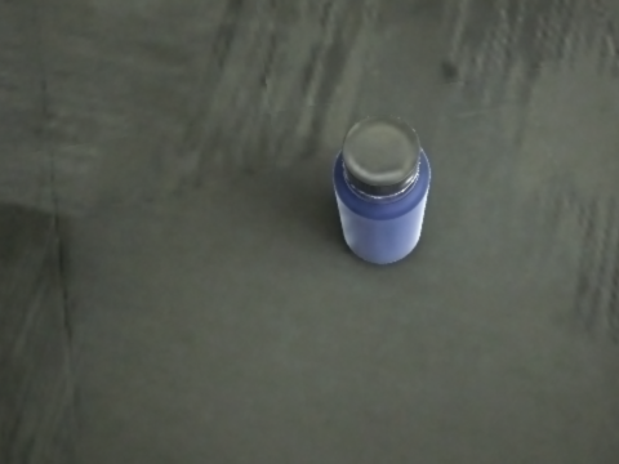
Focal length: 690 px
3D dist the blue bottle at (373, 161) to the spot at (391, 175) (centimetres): 2.0
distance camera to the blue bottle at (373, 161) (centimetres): 58.9
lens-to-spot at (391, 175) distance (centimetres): 58.4
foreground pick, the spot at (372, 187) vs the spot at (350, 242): spot at (372, 187)
